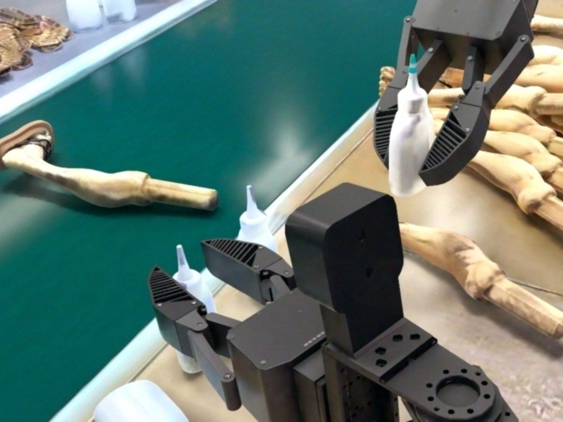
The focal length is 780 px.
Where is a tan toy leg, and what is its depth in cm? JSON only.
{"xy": [491, 276], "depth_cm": 58.9}
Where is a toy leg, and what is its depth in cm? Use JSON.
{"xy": [522, 185], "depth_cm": 69.6}
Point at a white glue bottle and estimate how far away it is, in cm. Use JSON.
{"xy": [411, 136], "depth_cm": 54.4}
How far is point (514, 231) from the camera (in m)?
0.687
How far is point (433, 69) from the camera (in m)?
0.599
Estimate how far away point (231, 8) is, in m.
1.209
